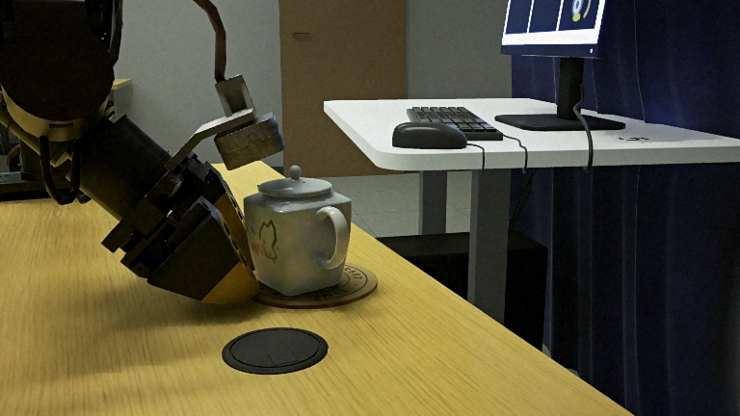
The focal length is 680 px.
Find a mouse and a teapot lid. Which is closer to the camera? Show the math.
Mouse: at (442, 131), depth ≈ 100.2 cm
Teapot lid: at (298, 189), depth ≈ 45.8 cm
Comparison: 45.8 < 100.2
Answer: teapot lid
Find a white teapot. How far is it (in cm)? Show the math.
Location: (294, 241)
Edges: (296, 294), (297, 196)
Apparent size = √((297 - 296)² + (294 - 196)²) = 98 px
Real size ≈ 6.8 cm
Distance = focal length · real size / apparent size = 680 · 6.8 / 98 = 47.2 cm
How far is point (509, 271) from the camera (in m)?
1.737
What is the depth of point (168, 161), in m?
0.461
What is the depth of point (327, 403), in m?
0.336
